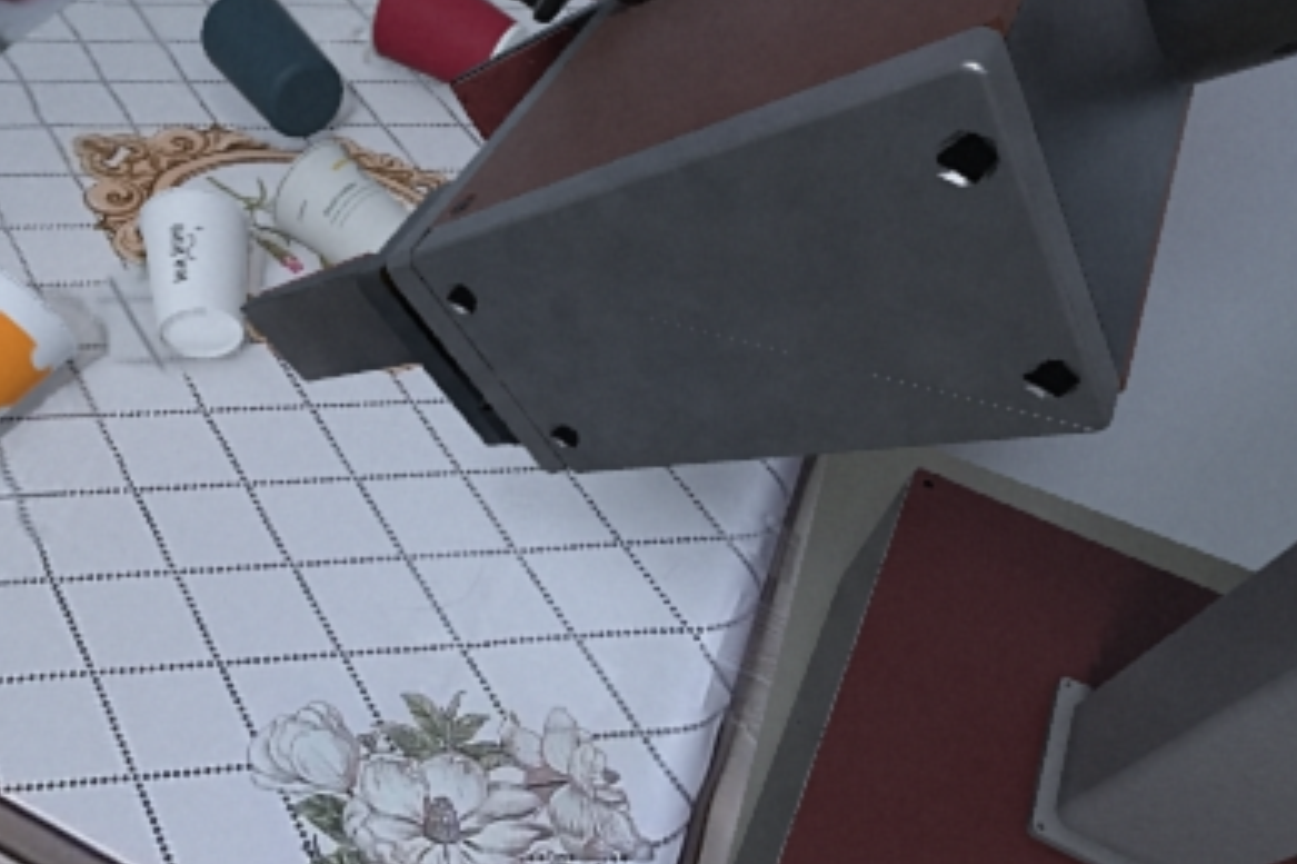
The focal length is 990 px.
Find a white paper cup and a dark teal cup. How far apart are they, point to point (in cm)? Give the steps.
White paper cup: pixel (188, 288), depth ≈ 59.7 cm
Dark teal cup: pixel (255, 51), depth ≈ 72.7 cm
Difference in the image plane ≈ 20.1 cm
Depth difference = 72.7 − 59.7 = 13.0 cm
Distance = √(difference in the image plane² + depth difference²) = √(20.1² + 13.0²) = 23.9 cm
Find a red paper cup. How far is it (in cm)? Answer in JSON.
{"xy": [438, 25], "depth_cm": 76.8}
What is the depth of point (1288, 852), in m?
0.794
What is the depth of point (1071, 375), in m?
0.099
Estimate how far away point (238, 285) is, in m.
0.621
